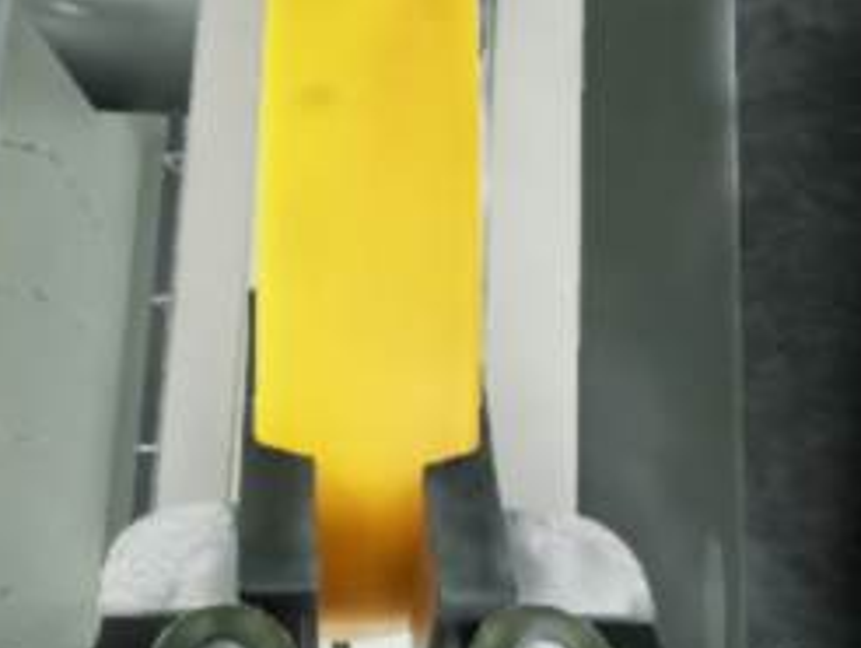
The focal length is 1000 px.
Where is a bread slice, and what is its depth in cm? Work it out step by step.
Position in the image: (323, 359)
Edges: (259, 236), (479, 236)
Apparent size = 479 − 259 = 220 px
True size ≈ 2.1 cm
Distance = focal length × true size ÷ apparent size = 1000 × 2.1 ÷ 220 = 9.5 cm
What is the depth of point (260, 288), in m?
0.094
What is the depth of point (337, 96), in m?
0.095
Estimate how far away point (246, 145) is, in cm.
15.8
